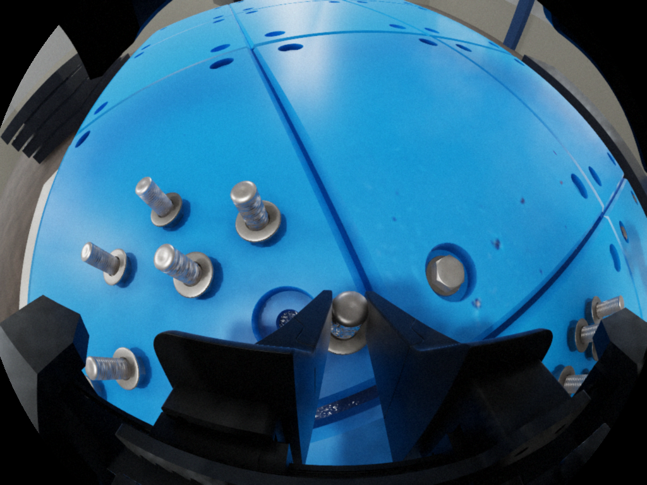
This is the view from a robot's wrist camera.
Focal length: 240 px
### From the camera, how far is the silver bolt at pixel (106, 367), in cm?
9.0 cm.

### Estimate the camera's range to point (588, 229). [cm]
17.1 cm.

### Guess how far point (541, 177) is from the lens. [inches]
7.7 in.

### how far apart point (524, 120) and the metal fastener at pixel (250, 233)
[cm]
42.9 cm.

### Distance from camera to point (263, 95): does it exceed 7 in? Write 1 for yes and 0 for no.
1

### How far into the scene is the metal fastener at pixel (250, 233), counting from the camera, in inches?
6.0 in.

